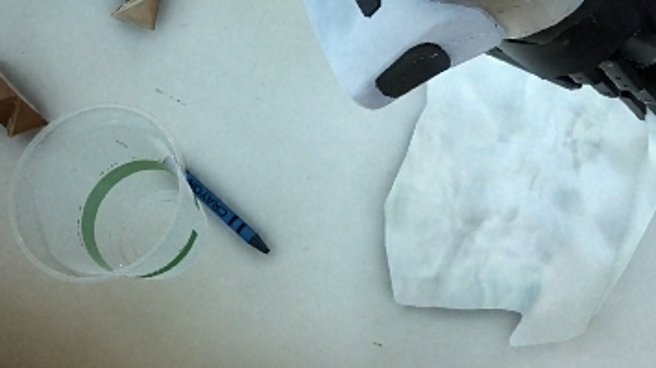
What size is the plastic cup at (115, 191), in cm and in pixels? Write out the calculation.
Physical span ≈ 9.8 cm
Edge pixels: (7, 199), (189, 186)
Span in the image = √((189 - 7)² + (199 - 186)²) = 182 px
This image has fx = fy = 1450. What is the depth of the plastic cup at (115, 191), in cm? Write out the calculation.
Distance from the camera = focal length · physical span / span in the image = 1450 · 9.8 / 182 = 78.1 cm
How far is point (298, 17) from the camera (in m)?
0.902
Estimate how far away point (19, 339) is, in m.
0.845
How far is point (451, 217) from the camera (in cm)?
83.6
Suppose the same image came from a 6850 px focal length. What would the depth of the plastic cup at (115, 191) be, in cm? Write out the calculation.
Distance from the camera = focal length · physical span / span in the image = 6850 · 9.8 / 182 = 368.8 cm
